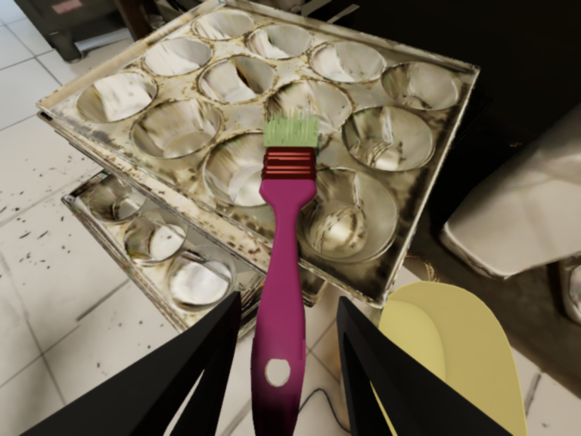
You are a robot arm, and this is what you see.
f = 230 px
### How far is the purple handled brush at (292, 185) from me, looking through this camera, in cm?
15.1 centimeters

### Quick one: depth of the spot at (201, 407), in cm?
7.8 centimeters

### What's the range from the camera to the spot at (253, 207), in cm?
16.2 centimeters

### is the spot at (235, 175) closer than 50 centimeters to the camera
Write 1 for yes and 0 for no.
1

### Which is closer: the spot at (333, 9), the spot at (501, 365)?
the spot at (501, 365)

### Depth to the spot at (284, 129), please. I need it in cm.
18.3 centimeters

